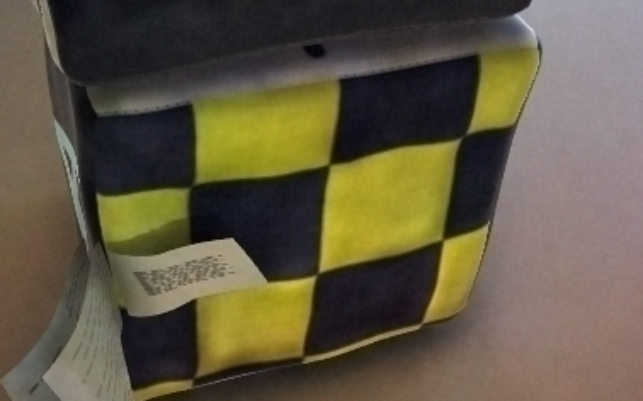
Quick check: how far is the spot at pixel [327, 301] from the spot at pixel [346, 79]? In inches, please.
2 inches

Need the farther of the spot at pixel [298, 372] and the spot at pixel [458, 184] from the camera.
The spot at pixel [298, 372]

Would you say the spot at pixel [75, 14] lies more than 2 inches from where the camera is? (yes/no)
Yes

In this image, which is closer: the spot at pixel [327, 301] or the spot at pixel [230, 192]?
The spot at pixel [230, 192]

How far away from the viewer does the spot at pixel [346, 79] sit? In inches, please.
5 inches

